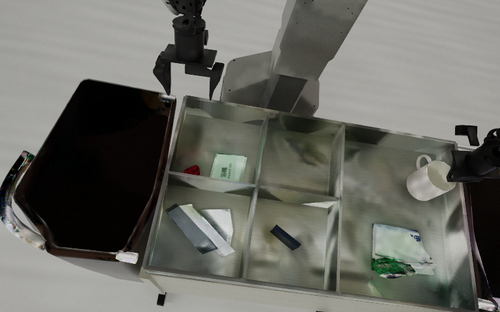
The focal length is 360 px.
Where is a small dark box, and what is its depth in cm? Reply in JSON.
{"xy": [293, 244], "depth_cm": 84.5}
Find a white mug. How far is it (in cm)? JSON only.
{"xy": [422, 180], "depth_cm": 90.7}
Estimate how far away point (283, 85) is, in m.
1.357
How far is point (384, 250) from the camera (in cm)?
88.2
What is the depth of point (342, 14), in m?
1.002
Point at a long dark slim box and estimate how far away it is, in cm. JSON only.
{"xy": [188, 226], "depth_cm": 84.1}
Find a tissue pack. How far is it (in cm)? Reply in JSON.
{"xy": [393, 240], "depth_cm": 89.9}
